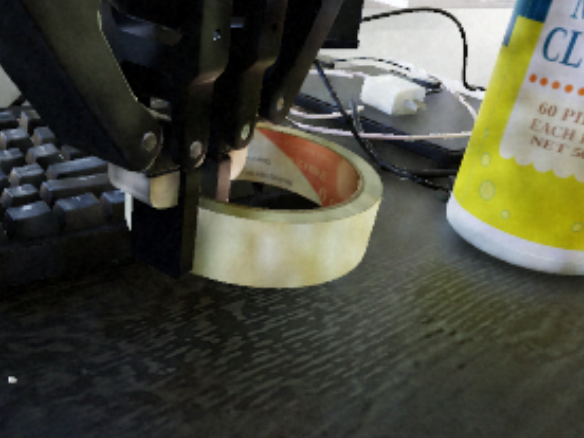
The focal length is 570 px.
Of the pair the white adapter at x=396, y=100 and the spot at x=538, y=144, the one farther out is the white adapter at x=396, y=100.
Of the pair the spot at x=58, y=233 and the beige tape roll at x=345, y=216, the one farther out is the spot at x=58, y=233.
Of the pair the spot at x=303, y=250 and the spot at x=515, y=56, the one farther out is the spot at x=515, y=56.
Of the pair the spot at x=66, y=269 and the spot at x=532, y=83, the one farther out is the spot at x=532, y=83.
The distance from the camera to the spot at x=24, y=348 is 22.7 cm.
The real-world distance between the white adapter at x=396, y=100 and the beige tape roll at x=345, y=216 is approximately 39.5 cm.
